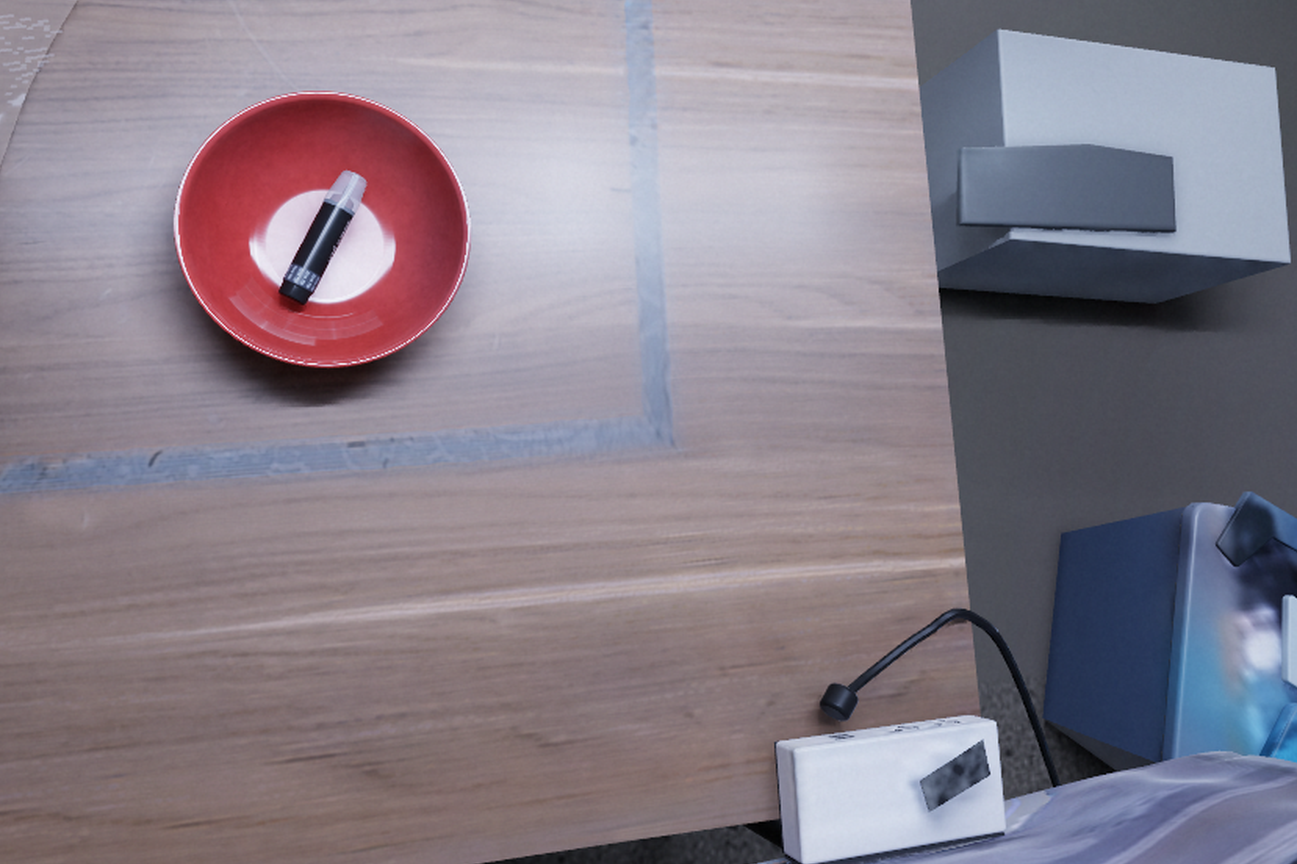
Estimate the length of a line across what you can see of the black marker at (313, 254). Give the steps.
True span ≈ 6.3 cm
Opposite edges: (290, 300), (339, 206)
Span in pixels = √((339 − 290)² + (300 − 206)²) = 106 px
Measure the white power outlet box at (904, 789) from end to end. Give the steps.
True span ≈ 14.6 cm
Opposite edges: (779, 807), (1000, 776)
Span in pixels = √((1000 − 779)² + (807 − 776)²) = 223 px
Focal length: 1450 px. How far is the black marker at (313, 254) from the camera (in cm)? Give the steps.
Distance from the camera = focal length × true span / span in pixels = 1450 × 6.3 / 106 = 86.2 cm
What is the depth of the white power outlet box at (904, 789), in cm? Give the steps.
Distance from the camera = focal length × true span / span in pixels = 1450 × 14.6 / 223 = 94.9 cm
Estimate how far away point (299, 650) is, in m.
0.855
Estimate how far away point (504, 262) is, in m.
0.925
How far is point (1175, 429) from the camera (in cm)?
207.4
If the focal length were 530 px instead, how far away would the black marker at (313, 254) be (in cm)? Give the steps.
Distance from the camera = focal length × true span / span in pixels = 530 × 6.3 / 106 = 31.5 cm
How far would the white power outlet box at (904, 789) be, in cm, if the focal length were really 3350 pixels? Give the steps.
Distance from the camera = focal length × true span / span in pixels = 3350 × 14.6 / 223 = 219.3 cm
